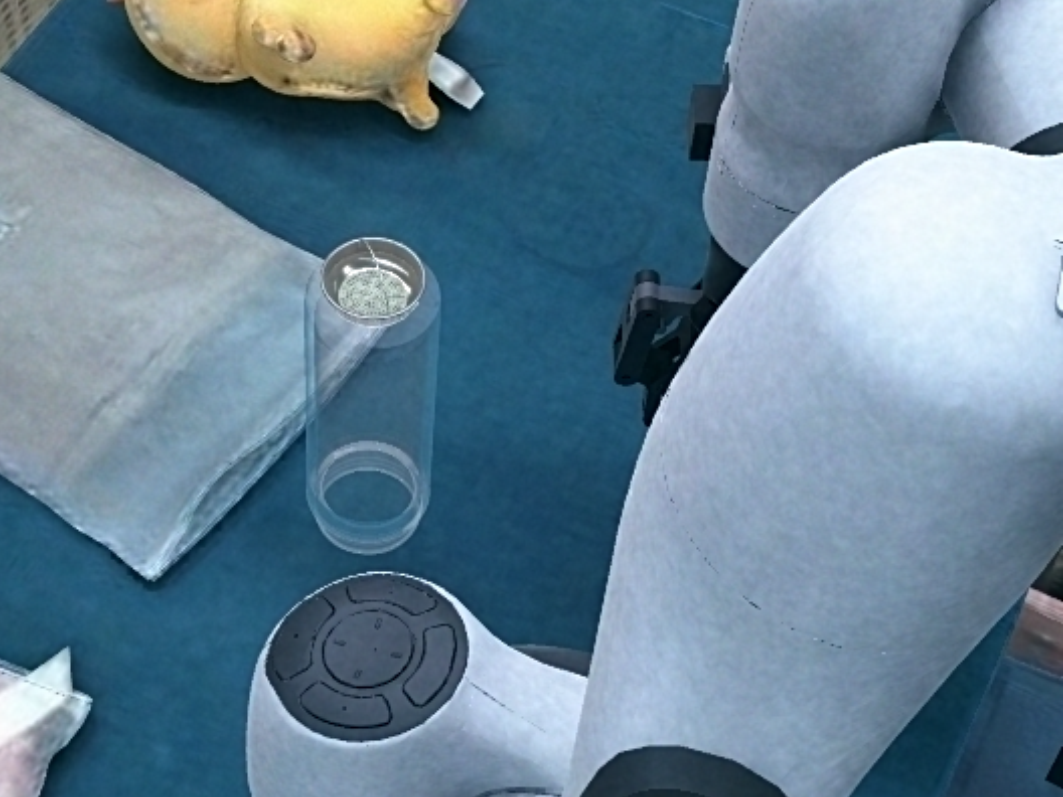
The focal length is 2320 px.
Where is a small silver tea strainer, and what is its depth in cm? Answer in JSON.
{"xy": [377, 286], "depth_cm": 113.5}
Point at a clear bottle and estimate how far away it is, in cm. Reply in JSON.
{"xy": [351, 365], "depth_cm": 112.4}
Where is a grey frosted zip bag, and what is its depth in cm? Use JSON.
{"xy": [117, 329], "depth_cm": 133.0}
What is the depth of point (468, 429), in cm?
132.0
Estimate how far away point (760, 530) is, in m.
0.586
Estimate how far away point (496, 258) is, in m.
1.397
